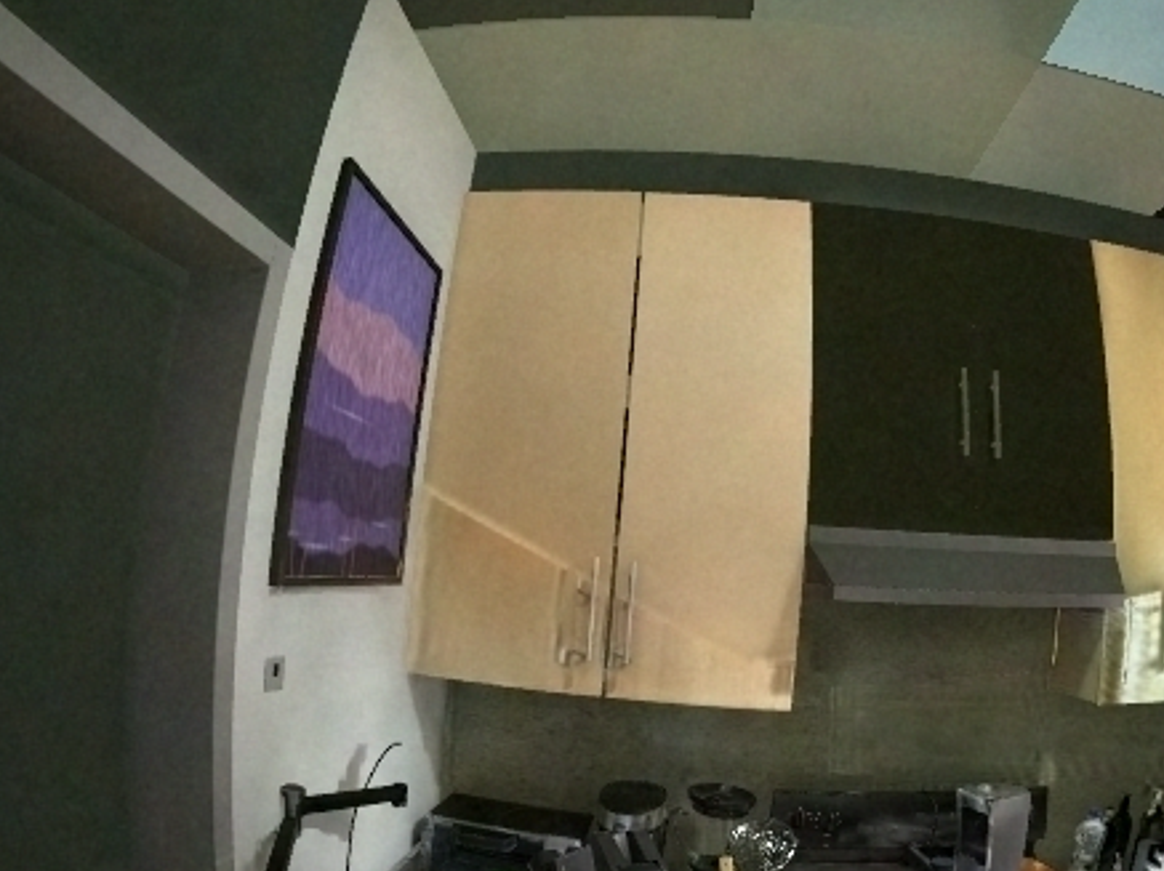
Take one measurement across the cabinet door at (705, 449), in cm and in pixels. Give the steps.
Real span ≈ 40.0 cm
Edge pixels: (626, 443), (809, 458)
Apparent span = sqrt((809 - 626)^2 + (458 - 443)^2) = 184 px
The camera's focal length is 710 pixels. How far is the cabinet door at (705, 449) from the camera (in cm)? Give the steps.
Distance = focal length * real span / apparent span = 710 * 40.0 / 184 = 154.3 cm
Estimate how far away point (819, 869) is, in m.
1.512
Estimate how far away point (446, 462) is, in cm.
157.6
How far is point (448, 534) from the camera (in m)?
1.553
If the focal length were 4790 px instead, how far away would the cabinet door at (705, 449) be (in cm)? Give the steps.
Distance = focal length * real span / apparent span = 4790 * 40.0 / 184 = 1041.3 cm
